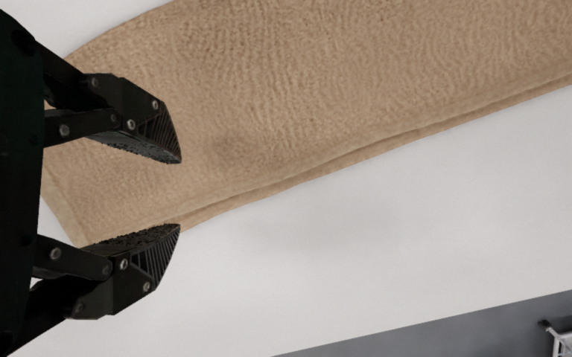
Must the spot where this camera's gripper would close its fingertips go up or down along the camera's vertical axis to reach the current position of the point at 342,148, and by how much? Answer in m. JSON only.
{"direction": "up", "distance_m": 0.038}

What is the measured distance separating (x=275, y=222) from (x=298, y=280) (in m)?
0.073

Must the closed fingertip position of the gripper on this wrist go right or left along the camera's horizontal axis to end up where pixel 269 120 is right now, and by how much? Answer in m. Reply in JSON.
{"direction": "right", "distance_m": 0.068}

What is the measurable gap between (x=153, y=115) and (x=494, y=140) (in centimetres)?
28.4

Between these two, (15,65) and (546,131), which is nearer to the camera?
(15,65)

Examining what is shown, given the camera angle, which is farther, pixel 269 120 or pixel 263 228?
pixel 263 228

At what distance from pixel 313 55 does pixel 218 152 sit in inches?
4.37

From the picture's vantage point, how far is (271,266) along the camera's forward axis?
0.898 feet

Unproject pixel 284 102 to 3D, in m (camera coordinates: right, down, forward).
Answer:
(-0.002, -0.063, 0.218)

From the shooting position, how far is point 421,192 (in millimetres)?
257

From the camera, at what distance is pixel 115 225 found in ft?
0.794

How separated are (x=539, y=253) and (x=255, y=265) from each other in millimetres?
303

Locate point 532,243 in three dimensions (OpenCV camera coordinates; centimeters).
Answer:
(26.0, 6.9, 27.9)

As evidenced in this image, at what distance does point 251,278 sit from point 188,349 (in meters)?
0.120

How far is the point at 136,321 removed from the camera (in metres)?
0.286

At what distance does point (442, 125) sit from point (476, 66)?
0.167 ft

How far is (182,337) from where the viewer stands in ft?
0.969

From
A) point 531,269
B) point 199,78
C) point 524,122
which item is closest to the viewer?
point 199,78

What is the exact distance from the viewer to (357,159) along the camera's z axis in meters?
0.240

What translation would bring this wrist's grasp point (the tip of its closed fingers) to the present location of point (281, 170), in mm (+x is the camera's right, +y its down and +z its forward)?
(78, -18, 38)

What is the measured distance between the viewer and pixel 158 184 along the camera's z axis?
0.766ft

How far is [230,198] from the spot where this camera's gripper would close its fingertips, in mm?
59

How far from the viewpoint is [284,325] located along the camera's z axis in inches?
11.68

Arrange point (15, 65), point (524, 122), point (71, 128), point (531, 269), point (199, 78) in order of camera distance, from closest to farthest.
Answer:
point (15, 65) < point (71, 128) < point (199, 78) < point (524, 122) < point (531, 269)

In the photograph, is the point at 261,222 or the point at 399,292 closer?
the point at 261,222

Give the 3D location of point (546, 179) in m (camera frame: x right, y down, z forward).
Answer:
(0.255, 0.001, 0.258)

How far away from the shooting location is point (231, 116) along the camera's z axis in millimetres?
219
